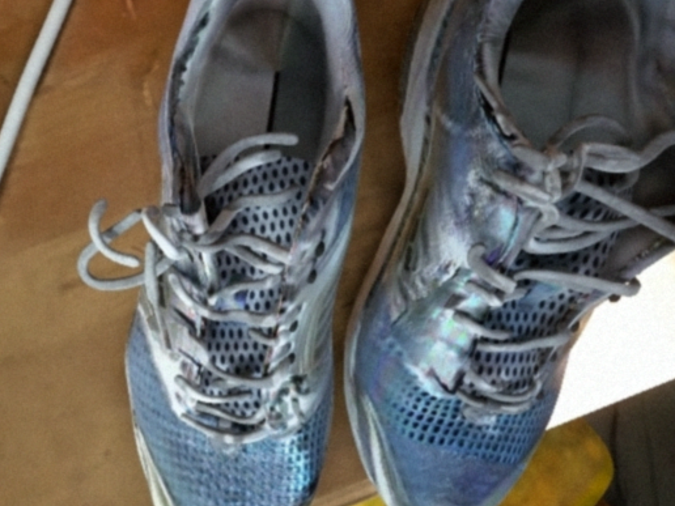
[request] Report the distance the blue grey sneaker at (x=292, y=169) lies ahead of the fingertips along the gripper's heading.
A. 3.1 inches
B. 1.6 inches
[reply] A.
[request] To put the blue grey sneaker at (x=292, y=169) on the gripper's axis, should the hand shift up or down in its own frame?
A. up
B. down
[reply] A.
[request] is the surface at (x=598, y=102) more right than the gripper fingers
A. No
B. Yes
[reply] B.
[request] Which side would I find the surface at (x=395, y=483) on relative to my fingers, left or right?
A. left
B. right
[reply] B.
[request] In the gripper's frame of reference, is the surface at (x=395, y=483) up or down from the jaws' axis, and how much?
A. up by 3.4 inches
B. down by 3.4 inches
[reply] B.
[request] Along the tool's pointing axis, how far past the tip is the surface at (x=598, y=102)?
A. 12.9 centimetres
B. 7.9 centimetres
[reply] A.
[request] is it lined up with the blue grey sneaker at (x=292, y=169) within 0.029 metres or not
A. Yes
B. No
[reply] B.
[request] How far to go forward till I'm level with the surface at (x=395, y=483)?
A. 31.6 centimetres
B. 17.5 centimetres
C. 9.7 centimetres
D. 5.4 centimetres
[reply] C.
